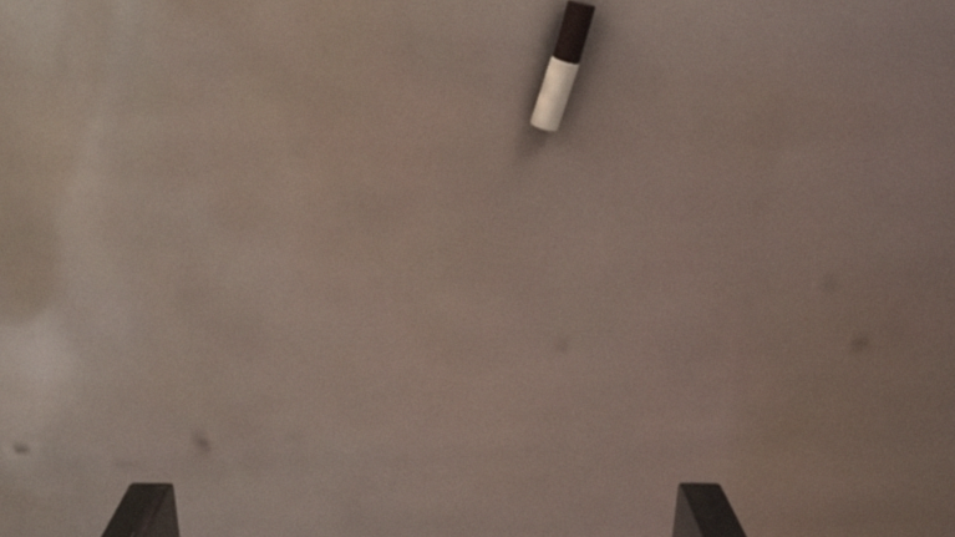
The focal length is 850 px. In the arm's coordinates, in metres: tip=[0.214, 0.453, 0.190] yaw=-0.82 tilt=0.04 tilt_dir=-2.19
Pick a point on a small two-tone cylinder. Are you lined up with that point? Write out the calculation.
Small two-tone cylinder: at (552, 111)
Going straight down, the gripper lands at: (429, 181)
Gap right in the image ≈ 0.043 m
Gap up in the image ≈ 0.030 m
Image right, in the arm's axes = (cos(yaw), sin(yaw)) = (cos(-0.82), sin(-0.82)) = (0.682, -0.731)
Image up, in the arm's axes = (-sin(yaw), cos(yaw)) = (0.731, 0.682)
Move = gap right × image right + gap up × image up = 0.043 × (0.682, -0.731) + 0.030 × (0.731, 0.682) = (0.051, -0.011) m
Goal = tip + move = (0.214, 0.453) + (0.051, -0.011) = (0.265, 0.442) m
Length of the move = √(0.051² + (-0.011)²) = 0.052 m
Lined up (within 0.02 m)? 0.052 ≥ 0.02, so no
